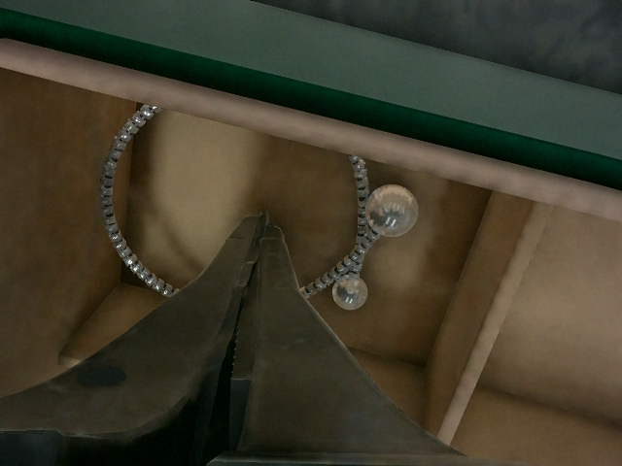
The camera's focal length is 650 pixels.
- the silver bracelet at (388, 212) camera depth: 0.134 metres
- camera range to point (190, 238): 0.155 metres
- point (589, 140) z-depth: 0.087 metres
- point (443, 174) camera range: 0.077 metres
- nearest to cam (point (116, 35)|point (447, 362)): Point (116, 35)
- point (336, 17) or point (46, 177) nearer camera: Point (46, 177)
